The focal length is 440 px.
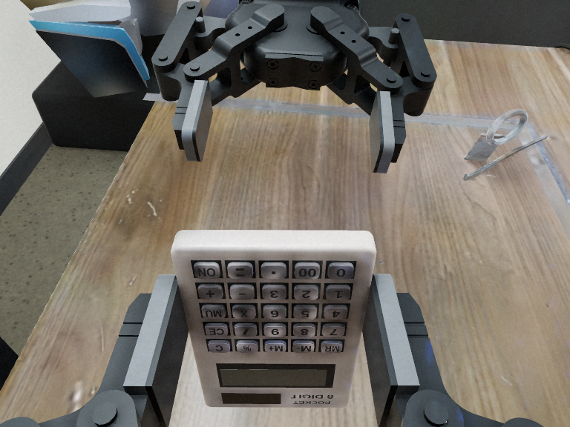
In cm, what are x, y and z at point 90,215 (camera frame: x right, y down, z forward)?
(-70.6, 0.7, 157.8)

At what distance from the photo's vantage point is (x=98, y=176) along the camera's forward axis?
67.65 inches

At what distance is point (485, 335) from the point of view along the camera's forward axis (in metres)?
0.337

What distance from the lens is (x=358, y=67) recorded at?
0.748 ft

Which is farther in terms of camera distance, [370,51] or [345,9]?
[345,9]

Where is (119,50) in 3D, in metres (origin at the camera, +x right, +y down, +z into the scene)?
(-0.501, -0.494, 1.322)

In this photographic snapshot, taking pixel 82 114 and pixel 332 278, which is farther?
pixel 82 114

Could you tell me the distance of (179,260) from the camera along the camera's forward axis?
117mm

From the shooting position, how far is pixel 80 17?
133.0 centimetres

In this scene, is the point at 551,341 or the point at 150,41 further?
the point at 150,41

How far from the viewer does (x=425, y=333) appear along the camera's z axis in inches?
4.55

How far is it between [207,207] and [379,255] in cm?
16.9

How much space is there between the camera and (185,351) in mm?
322

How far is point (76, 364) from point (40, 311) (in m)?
1.169

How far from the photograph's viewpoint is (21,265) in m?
1.421

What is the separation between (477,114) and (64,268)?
1.331m

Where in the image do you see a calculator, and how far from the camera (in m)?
(265, 342), 0.140 m

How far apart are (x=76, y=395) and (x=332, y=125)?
0.376 meters
